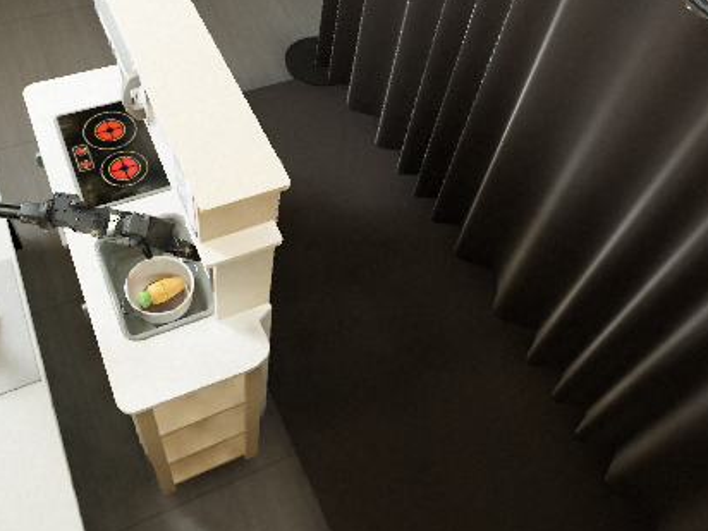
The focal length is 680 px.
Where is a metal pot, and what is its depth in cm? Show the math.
Position in the image: (134, 279)
Opposite edges: (125, 282), (192, 296)
Apparent size = sqrt((192 - 125)**2 + (296 - 282)**2) = 68 px
Real size ~ 12.8 cm
Distance from the camera = focal length * real size / apparent size = 680 * 12.8 / 68 = 128.0 cm
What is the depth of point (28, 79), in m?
2.280
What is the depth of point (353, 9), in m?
2.133
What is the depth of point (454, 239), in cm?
203.5
